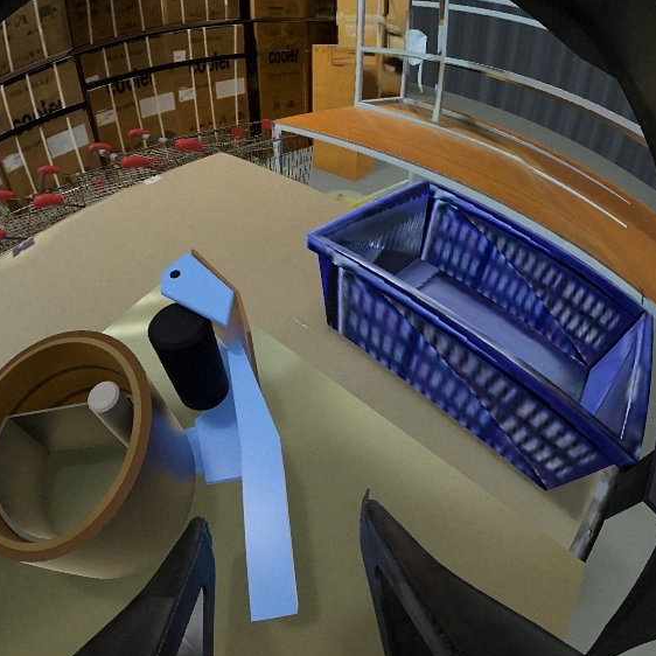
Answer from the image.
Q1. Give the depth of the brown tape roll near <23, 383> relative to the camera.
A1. About 10.5 cm.

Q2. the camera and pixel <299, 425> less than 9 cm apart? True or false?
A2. False.

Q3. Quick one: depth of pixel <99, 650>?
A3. About 3.1 cm.

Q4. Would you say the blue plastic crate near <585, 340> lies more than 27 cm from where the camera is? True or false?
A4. True.

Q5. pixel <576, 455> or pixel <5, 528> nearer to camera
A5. Pixel <5, 528>.

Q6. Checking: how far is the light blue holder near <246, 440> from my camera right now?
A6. About 10.1 cm.

